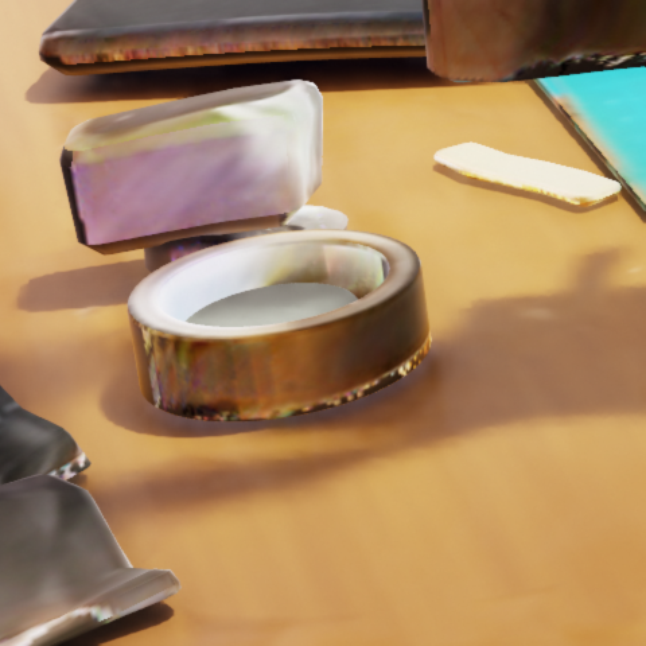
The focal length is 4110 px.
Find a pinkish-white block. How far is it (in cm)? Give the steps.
Pixel: (155, 167)
Edges: (66, 188), (322, 146)
Size in pixels = sqrt((322 - 66)^2 + (188 - 146)^2) = 259 px
True size: about 4.3 cm
Distance = focal length * true size / size in pixels = 4110 * 4.3 / 259 = 68.2 cm
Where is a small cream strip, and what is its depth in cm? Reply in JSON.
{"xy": [497, 170], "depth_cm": 70.5}
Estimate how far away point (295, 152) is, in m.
0.675
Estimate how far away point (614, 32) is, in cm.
59.5
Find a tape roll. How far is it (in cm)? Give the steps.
Pixel: (185, 351)
Edges: (133, 349), (426, 301)
Size in pixels = sqrt((426 - 133)^2 + (349 - 301)^2) = 297 px
True size: about 4.6 cm
Distance = focal length * true size / size in pixels = 4110 * 4.6 / 297 = 63.7 cm
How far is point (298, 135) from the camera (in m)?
0.674
